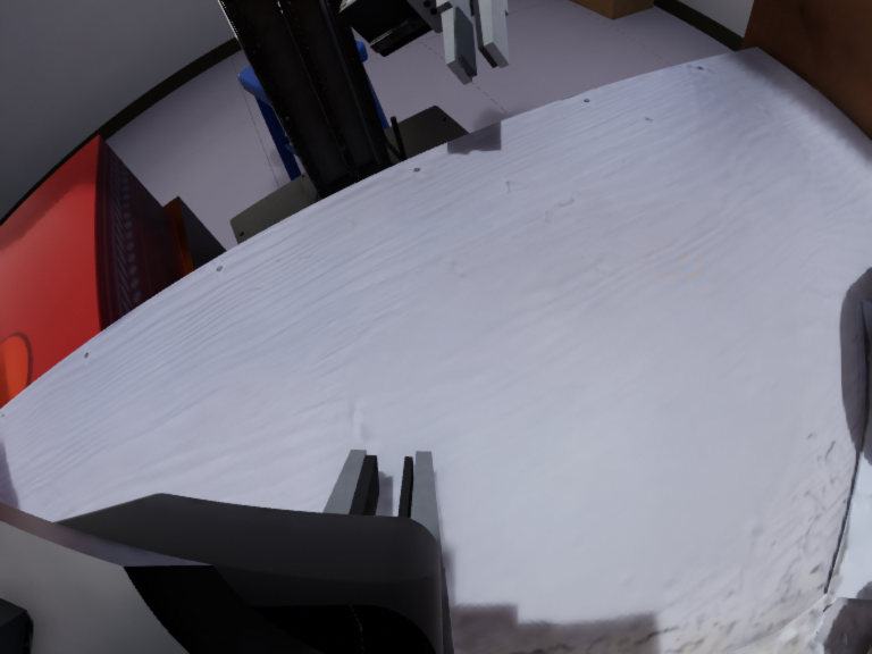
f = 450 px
Move the end effector until it points at the spot at pixel (379,189) — how far in each direction, sideways and vertical? [centimeters]
left: 1, up: 8
How far should you strafe to line up with the spot at pixel (608,300)? [centimeters]
right: 8
Along the gripper frame's vertical axis, how far is the spot at pixel (608,300) from where the gripper points? [centimeters]
up: 4
Tell me whether the jaws would still fall short of the spot at pixel (370,393) once pushed 9 cm along their axis. Write 1 for yes and 0 for no.
0
Suppose you drive the end effector forward by 4 cm. Would you still come up short of the spot at pixel (379,189)? Write 1 for yes and 0 for no.
1
